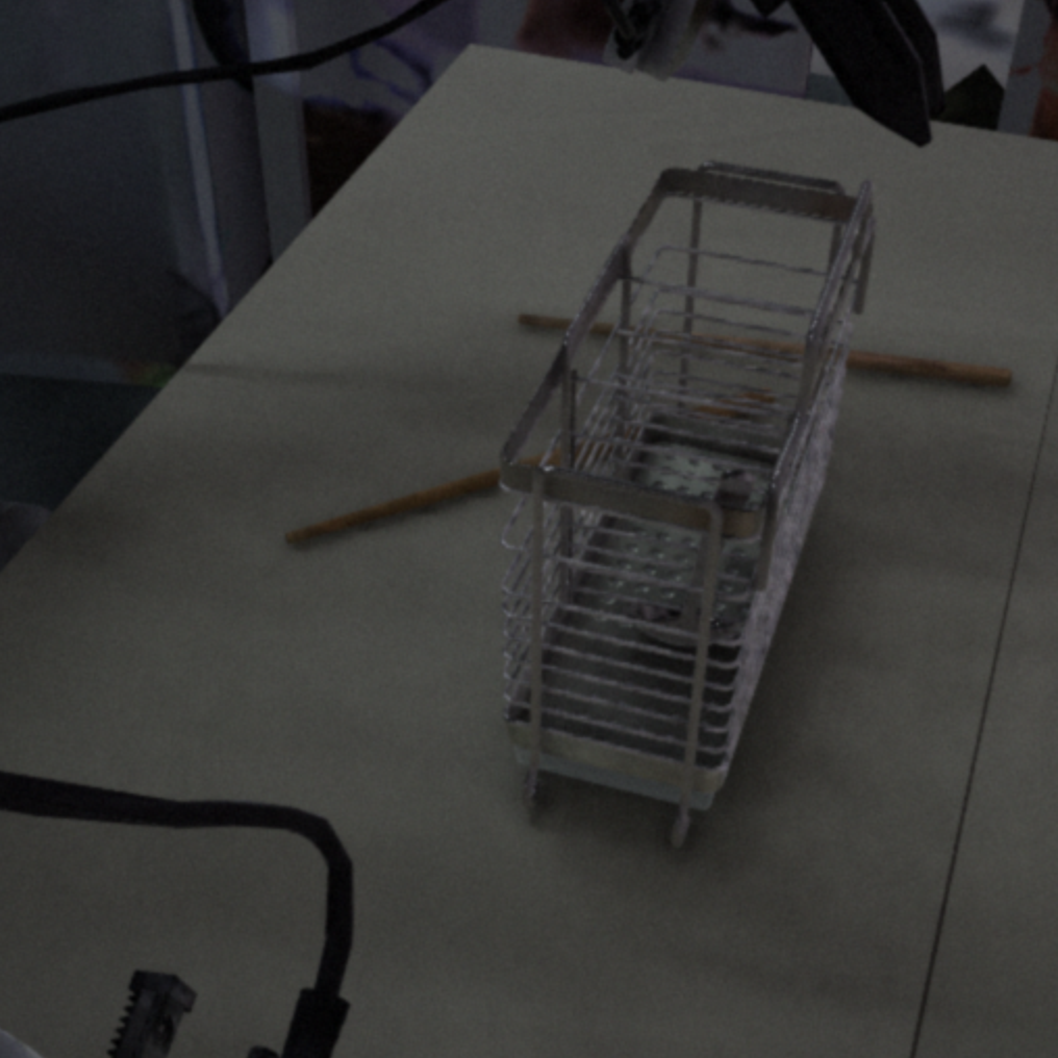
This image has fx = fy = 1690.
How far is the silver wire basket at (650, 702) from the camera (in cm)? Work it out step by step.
True size ≈ 24.5 cm
Edge pixels: (559, 774), (761, 168)
Apparent size = √((761 − 559)² + (774 − 168)²) = 639 px
Distance = focal length × true size / apparent size = 1690 × 24.5 / 639 = 64.8 cm
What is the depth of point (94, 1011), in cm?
54.0
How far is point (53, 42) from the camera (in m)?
1.827
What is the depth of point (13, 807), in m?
0.272
